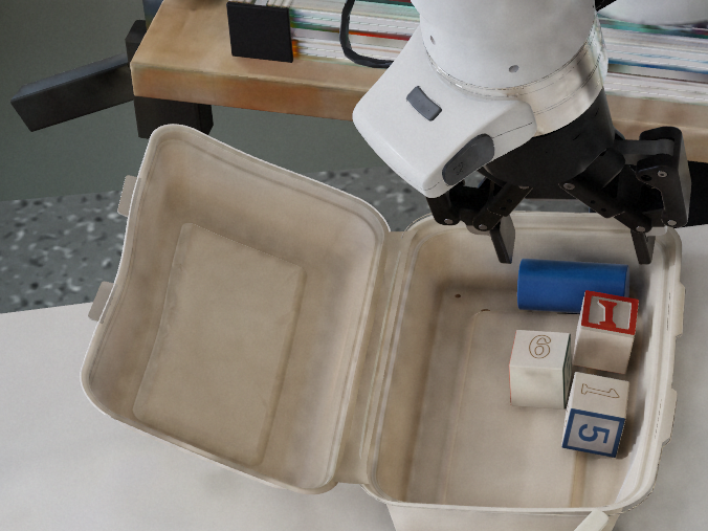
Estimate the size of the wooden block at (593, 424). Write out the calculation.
True span ≈ 4.1 cm
Endpoints: (588, 453), (602, 377)
Apparent span = √((602 - 588)² + (453 - 377)²) = 77 px
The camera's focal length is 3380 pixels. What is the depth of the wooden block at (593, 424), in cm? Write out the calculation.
Depth = focal length · true span / apparent span = 3380 · 4.1 / 77 = 180.0 cm
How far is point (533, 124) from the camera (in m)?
1.682
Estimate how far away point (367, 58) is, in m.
1.763
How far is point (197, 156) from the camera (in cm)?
187.5
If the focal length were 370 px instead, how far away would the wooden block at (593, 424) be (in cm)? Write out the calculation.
Depth = focal length · true span / apparent span = 370 · 4.1 / 77 = 19.7 cm
